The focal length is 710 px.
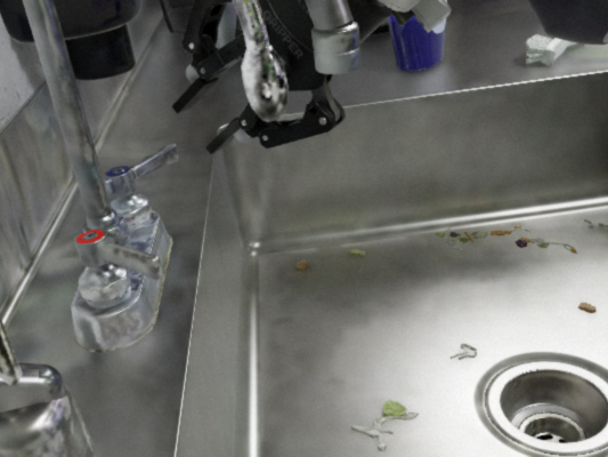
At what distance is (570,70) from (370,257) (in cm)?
31.2

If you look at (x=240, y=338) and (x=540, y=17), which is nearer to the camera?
(x=540, y=17)

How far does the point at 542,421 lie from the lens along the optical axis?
2.067 feet

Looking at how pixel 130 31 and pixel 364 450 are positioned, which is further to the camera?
pixel 130 31

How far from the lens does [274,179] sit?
32.40 inches

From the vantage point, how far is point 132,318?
1.458 ft

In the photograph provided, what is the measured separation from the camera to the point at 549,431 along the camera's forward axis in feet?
2.073

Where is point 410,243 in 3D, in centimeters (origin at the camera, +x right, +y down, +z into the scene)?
(12.5, 1.8, 83.2)

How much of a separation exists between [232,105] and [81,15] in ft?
0.969

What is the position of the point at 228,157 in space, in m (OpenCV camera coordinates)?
(-0.085, -0.080, 0.795)

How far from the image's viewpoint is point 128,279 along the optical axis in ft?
1.458

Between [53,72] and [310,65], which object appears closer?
[53,72]

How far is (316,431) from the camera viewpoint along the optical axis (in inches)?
23.15

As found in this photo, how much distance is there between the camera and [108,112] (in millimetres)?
846

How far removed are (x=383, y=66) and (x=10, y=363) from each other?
27.65 inches

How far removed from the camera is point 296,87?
0.485 meters

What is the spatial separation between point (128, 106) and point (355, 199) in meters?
0.307
